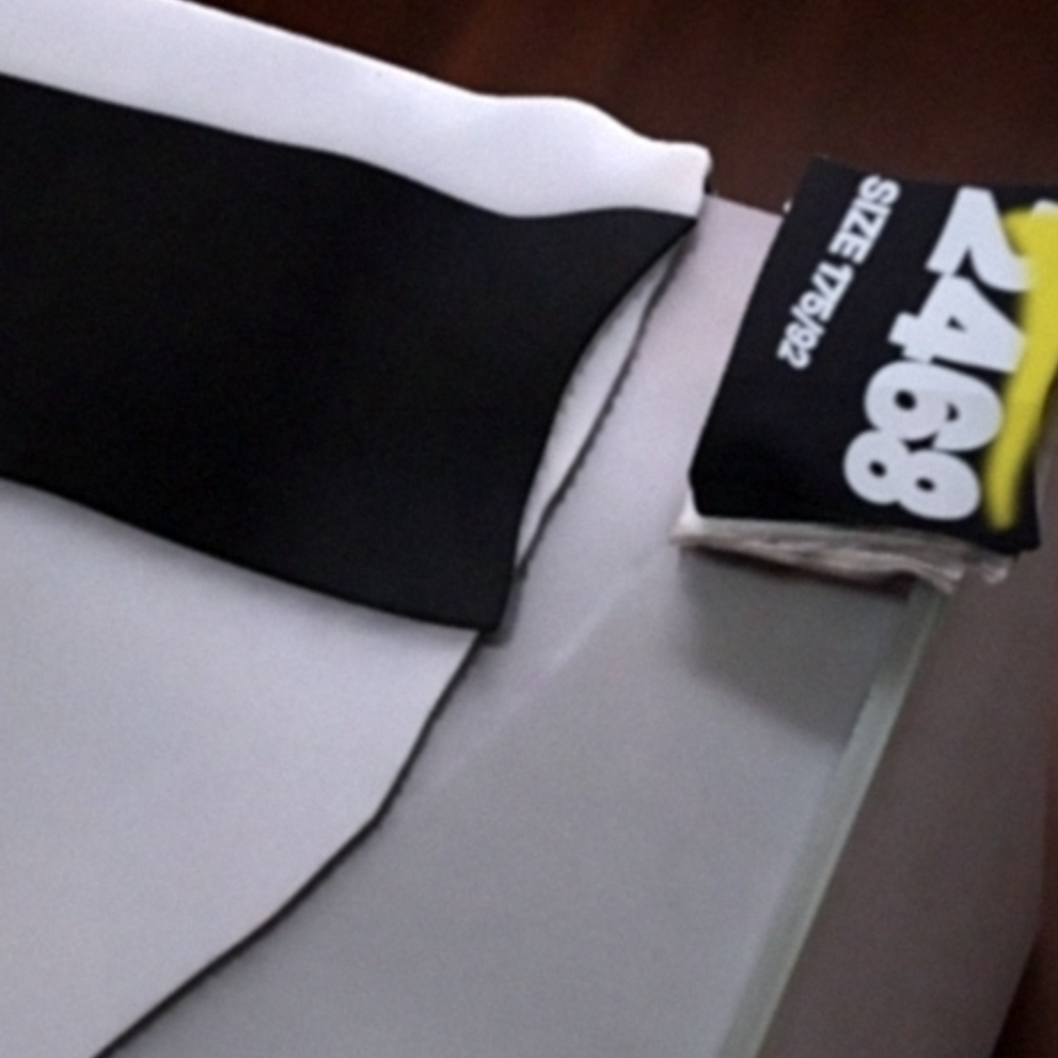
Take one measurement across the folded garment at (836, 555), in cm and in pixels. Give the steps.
Real size: about 9.2 cm
Edges: (748, 542), (963, 575)
Apparent size = sqrt((963 - 748)^2 + (575 - 542)^2) = 218 px
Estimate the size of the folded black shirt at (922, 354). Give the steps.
Real size: about 13.4 cm
Edges: (742, 316), (1053, 382)
Apparent size = sqrt((1053 - 742)^2 + (382 - 316)^2) = 318 px
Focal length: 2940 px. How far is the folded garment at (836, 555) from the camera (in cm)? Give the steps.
Distance from the camera = focal length * real size / apparent size = 2940 * 9.2 / 218 = 124.1 cm
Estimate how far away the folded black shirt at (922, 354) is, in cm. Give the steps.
Distance from the camera = focal length * real size / apparent size = 2940 * 13.4 / 318 = 123.9 cm
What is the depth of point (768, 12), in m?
2.25
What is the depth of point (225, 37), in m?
1.36
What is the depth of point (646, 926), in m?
1.15
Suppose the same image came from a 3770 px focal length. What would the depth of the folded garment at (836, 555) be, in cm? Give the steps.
Distance from the camera = focal length * real size / apparent size = 3770 * 9.2 / 218 = 159.1 cm
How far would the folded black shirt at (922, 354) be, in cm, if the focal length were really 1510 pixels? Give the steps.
Distance from the camera = focal length * real size / apparent size = 1510 * 13.4 / 318 = 63.6 cm
